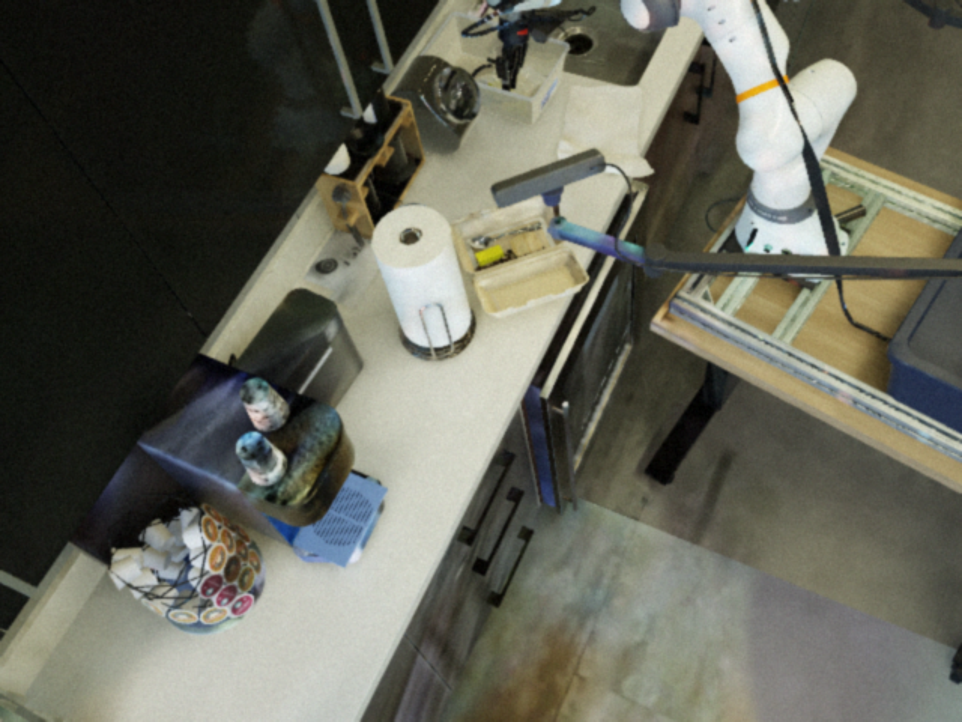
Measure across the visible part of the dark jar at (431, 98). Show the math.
True size: about 22.1 cm
Opposite edges: (409, 63), (461, 145)
Size in pixels = sqrt((461 - 409)^2 + (145 - 63)^2) = 97 px
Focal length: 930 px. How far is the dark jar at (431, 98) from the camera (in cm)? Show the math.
Depth = focal length * true size / size in pixels = 930 * 22.1 / 97 = 211.9 cm
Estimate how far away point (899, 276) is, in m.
1.365
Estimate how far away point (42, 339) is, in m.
1.036
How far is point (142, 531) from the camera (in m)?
1.668
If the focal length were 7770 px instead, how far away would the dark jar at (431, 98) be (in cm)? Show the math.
Depth = focal length * true size / size in pixels = 7770 * 22.1 / 97 = 1770.3 cm
